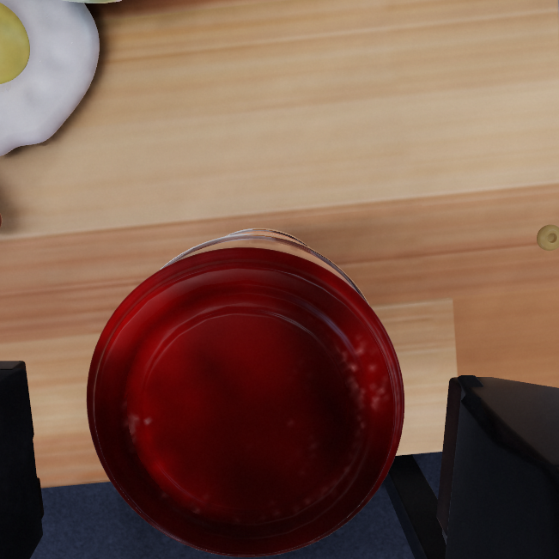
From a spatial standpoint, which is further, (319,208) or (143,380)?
(319,208)

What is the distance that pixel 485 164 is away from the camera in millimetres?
179

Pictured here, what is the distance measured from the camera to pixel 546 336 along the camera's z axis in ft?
0.605

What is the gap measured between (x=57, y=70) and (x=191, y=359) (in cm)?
12.1

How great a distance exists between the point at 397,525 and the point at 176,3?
708mm

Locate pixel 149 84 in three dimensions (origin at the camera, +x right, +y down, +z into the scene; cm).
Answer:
(-3.7, -5.5, 17.5)

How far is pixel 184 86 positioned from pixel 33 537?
0.434 feet

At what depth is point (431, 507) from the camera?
0.581 metres

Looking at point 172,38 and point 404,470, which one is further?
point 404,470

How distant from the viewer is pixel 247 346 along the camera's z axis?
79 mm

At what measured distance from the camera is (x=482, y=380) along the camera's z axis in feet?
0.247

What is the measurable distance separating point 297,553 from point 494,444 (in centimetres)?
76.0

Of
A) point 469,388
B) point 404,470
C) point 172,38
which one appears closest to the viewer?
point 469,388

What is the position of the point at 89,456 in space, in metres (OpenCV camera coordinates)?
(-0.058, 0.054, 0.187)

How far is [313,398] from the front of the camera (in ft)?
0.263

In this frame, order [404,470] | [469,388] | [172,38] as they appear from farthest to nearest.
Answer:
1. [404,470]
2. [172,38]
3. [469,388]

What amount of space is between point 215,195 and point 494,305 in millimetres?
88

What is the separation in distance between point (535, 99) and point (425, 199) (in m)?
0.041

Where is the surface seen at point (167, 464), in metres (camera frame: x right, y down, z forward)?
(-0.015, 0.025, 0.081)

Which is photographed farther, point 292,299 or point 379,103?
point 379,103

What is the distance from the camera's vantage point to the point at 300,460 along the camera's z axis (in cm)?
8.1

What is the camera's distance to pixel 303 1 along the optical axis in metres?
0.173

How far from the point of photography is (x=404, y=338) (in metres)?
0.184
